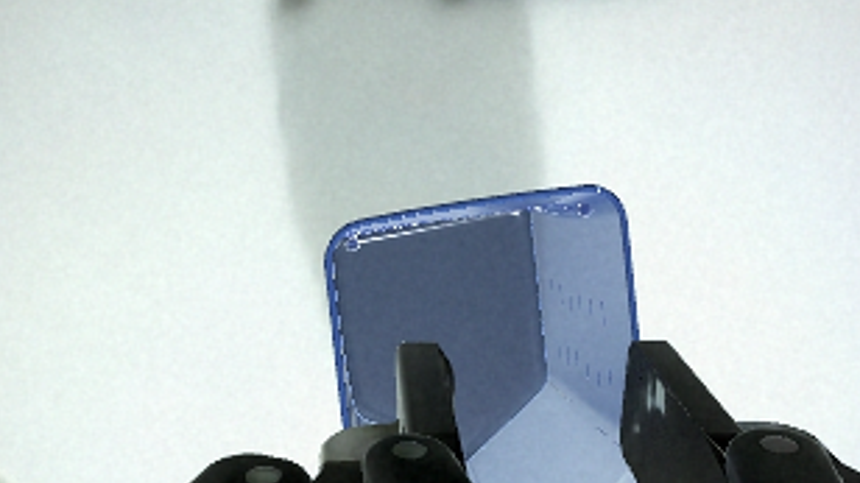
The TCP must translate sideways to align with pixel (x=104, y=369), by 3.8 in to the left.
The planar move that aligns the end effector with pixel (x=850, y=185) is 4.3 in to the right and 0.4 in up.
In the gripper's forward direction, the gap from the tips to pixel (x=347, y=205) measures 3.9 in.
To point right at pixel (x=347, y=205), I need to shift 1.2 in to the left and 0.3 in up.
Along the camera's viewing axis, pixel (x=104, y=369) is 10.4 in out.
The distance between the lens and pixel (x=850, y=185) is 10.7 in.
